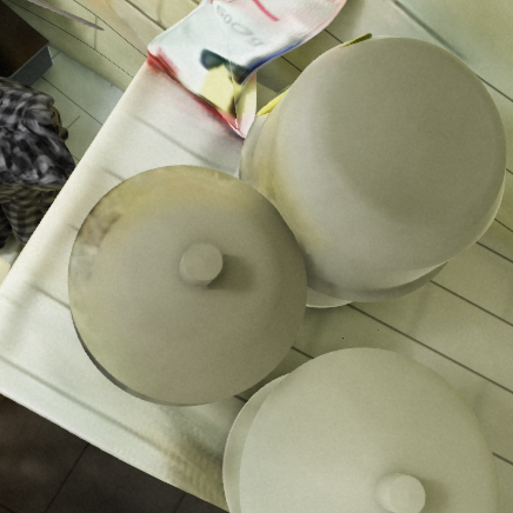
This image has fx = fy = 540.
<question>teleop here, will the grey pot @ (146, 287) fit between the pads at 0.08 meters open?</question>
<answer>No.</answer>
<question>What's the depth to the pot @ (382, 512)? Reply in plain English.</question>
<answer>Looking through the camera, the pot @ (382, 512) is about 0.403 meters away.</answer>
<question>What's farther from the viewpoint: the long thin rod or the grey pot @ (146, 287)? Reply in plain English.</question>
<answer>Of the two, the long thin rod and the grey pot @ (146, 287), the farther is the long thin rod.</answer>
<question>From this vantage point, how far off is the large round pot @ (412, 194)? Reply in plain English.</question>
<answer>The camera sees the large round pot @ (412, 194) at a depth of 0.403 meters.</answer>
